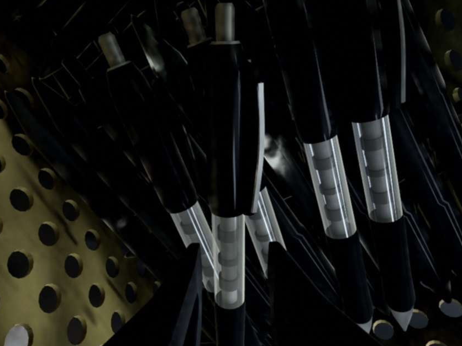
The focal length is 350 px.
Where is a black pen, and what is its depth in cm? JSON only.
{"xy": [222, 89], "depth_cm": 8.6}
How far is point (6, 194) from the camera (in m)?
0.11
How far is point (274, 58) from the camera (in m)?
0.10
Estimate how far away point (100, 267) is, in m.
0.14
